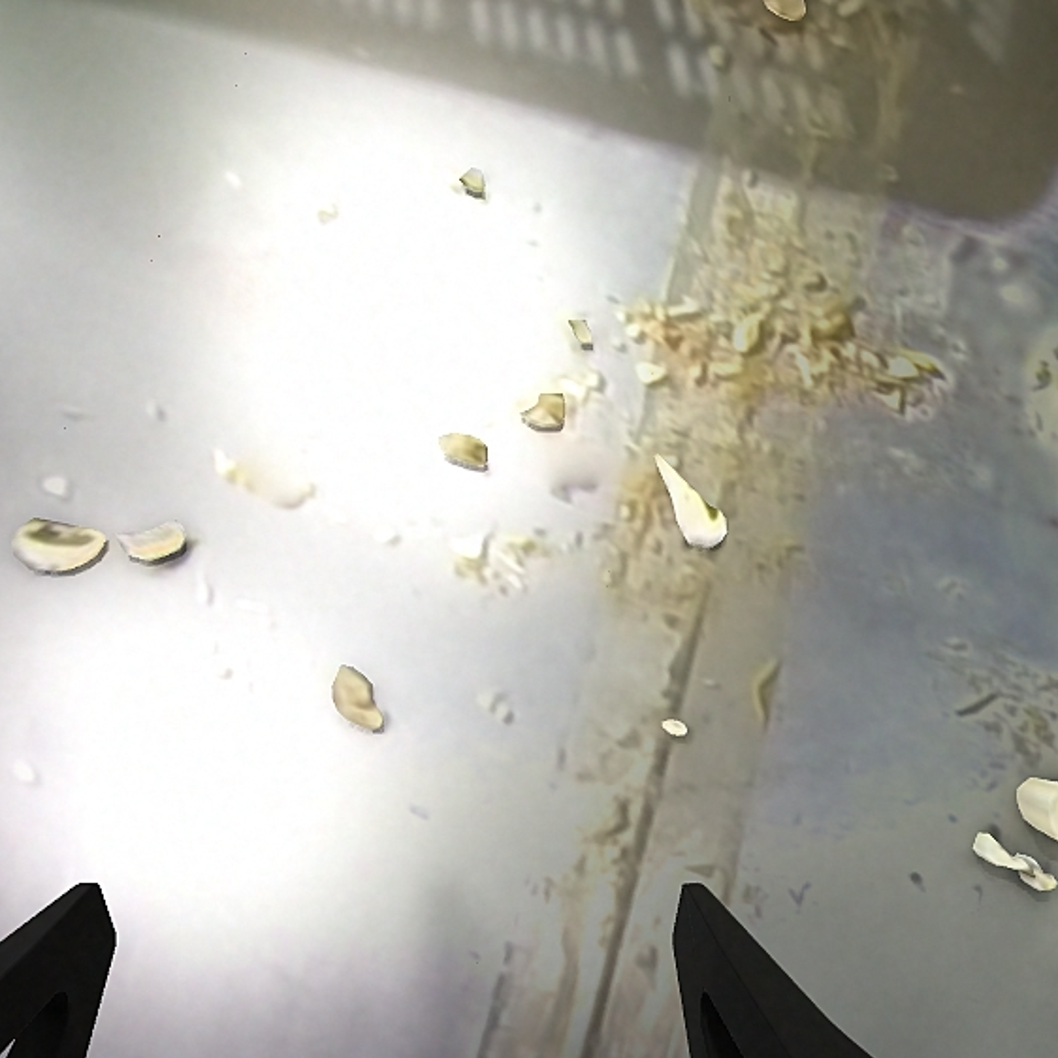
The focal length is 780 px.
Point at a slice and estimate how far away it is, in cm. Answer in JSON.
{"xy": [159, 539], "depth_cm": 26.5}
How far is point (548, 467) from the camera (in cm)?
27.4
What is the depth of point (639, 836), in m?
0.243
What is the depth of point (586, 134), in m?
0.310
